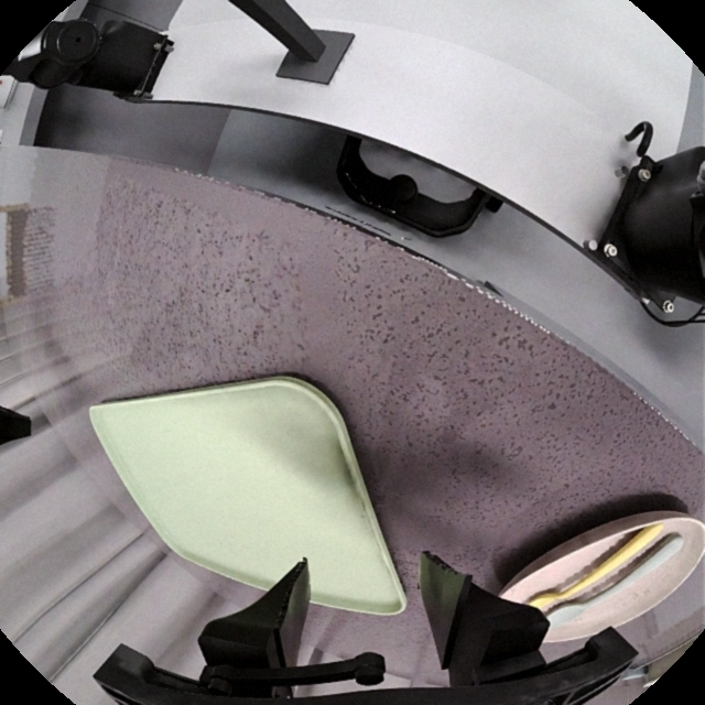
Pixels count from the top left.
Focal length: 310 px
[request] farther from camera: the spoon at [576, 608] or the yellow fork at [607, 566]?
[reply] spoon
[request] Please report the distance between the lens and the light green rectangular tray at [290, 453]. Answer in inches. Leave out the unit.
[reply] 7.8
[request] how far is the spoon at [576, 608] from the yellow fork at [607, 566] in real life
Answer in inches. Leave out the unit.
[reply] 3.3
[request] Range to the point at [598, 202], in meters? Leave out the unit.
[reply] 0.167
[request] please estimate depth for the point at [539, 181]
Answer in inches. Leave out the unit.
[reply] 7.1
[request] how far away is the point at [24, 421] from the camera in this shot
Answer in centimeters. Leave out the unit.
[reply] 20.2
